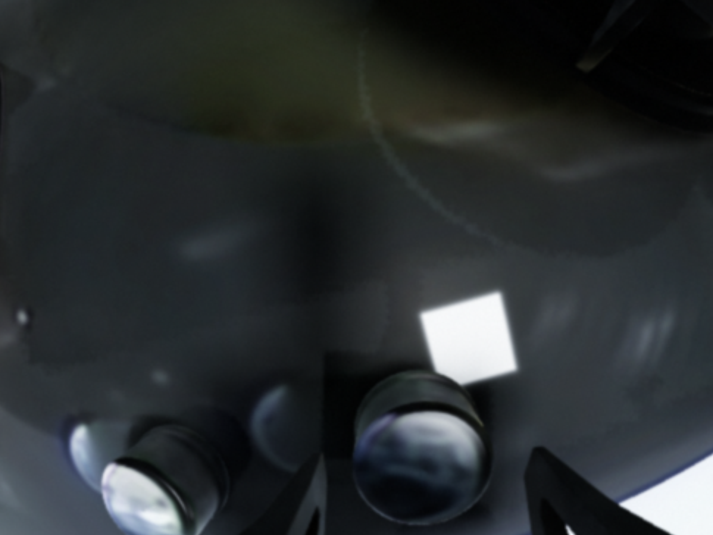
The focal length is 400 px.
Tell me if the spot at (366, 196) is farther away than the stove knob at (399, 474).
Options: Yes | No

Yes

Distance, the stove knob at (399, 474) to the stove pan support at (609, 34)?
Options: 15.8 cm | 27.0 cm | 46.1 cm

15.8 cm

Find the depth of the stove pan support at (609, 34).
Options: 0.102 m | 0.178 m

0.102 m

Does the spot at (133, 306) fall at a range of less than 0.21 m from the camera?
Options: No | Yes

Yes

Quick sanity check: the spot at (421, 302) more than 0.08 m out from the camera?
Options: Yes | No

Yes

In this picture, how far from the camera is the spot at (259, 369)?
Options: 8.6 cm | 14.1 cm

14.1 cm

